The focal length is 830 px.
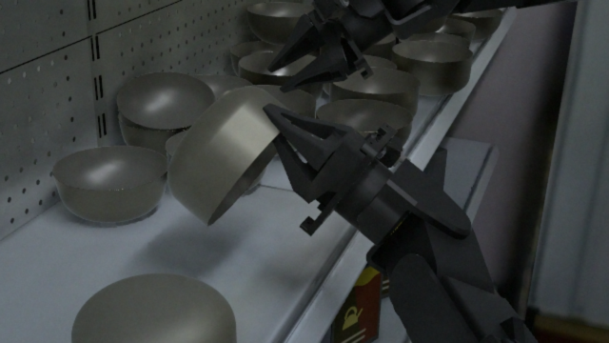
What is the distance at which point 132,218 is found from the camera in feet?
2.93

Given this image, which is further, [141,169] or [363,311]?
[363,311]

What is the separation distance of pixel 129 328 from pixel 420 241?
234mm

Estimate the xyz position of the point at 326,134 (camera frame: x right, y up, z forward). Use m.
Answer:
(0.019, 0.032, 0.726)

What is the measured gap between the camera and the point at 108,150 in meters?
0.97

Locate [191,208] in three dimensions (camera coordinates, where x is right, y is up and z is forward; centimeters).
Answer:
(-9.8, -3.2, 72.5)

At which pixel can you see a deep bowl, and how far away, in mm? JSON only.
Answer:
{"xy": [446, 66], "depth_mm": 1280}

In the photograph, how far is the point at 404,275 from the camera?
2.132 feet

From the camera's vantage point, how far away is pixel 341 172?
67.7 cm

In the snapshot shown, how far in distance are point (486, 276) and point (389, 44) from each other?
776 millimetres

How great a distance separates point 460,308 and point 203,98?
0.60 m

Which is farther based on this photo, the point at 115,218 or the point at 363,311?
the point at 363,311

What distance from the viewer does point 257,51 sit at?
1422 mm

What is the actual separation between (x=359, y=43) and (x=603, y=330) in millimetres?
1321

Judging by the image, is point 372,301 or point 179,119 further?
point 372,301

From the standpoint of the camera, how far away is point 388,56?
1388 millimetres

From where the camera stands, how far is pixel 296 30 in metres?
0.95

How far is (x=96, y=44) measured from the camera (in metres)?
1.01
